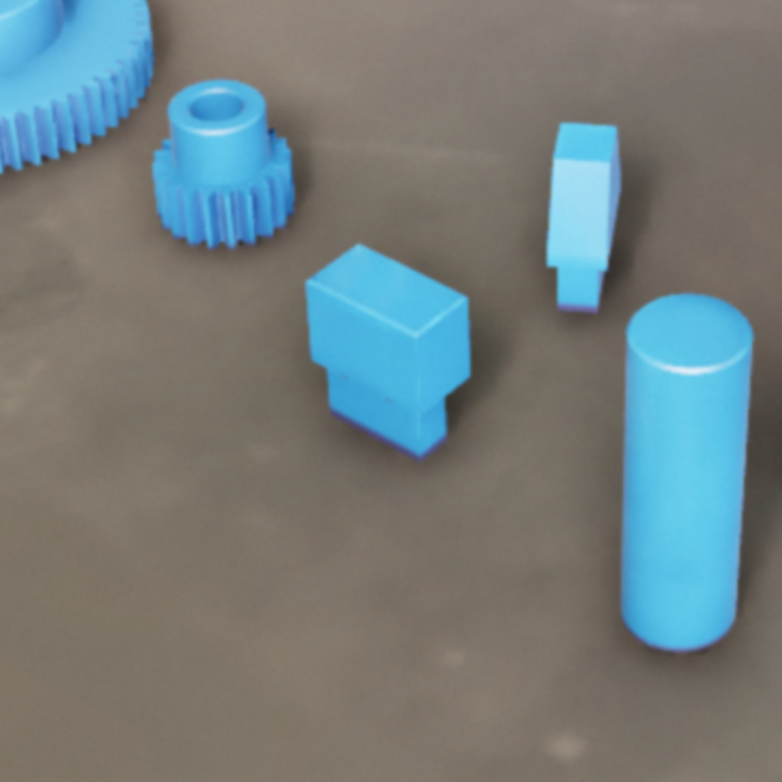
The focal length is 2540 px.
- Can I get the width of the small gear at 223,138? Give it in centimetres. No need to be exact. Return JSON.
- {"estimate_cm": 2}
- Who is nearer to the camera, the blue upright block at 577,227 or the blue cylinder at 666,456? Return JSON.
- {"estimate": "blue cylinder"}
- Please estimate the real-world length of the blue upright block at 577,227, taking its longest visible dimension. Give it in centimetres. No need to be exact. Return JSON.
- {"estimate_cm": 3}
